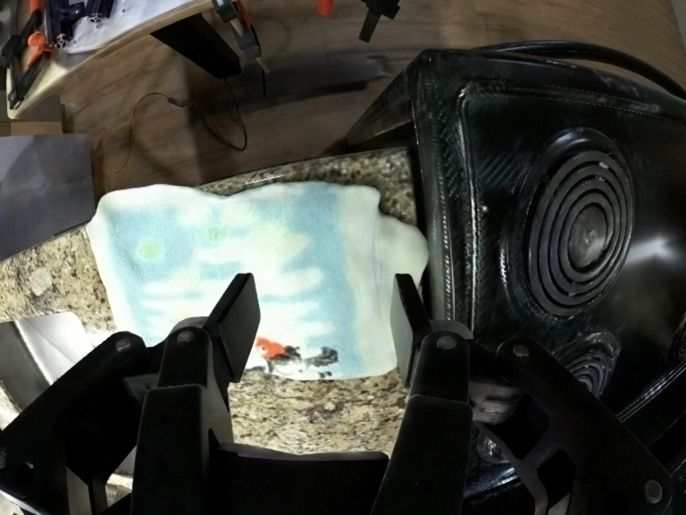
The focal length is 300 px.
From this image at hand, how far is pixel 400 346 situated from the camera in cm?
9.1

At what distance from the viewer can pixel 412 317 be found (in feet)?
0.27

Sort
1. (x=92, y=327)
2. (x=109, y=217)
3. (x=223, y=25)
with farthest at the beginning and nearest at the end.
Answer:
(x=223, y=25), (x=92, y=327), (x=109, y=217)

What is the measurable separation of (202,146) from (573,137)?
3.706 feet

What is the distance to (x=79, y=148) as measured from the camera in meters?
0.77

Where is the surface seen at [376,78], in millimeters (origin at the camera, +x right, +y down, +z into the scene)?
(122, -654, 947)

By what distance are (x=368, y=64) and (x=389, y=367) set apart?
3.415ft

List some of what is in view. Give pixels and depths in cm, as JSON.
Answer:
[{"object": "stove coil", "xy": [586, 231], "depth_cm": 19.3}]

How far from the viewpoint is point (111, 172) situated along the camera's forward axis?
38.15 inches

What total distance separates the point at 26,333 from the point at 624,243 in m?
1.13

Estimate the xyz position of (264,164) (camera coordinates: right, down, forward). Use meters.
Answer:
(-0.287, -0.339, 1.030)

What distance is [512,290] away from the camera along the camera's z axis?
0.21m

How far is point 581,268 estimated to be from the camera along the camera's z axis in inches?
9.60

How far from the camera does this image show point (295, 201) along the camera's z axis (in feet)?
0.69

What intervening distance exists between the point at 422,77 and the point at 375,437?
0.39m

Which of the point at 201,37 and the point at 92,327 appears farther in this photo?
the point at 201,37

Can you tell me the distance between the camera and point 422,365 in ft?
0.20

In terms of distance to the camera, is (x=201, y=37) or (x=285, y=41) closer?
(x=201, y=37)
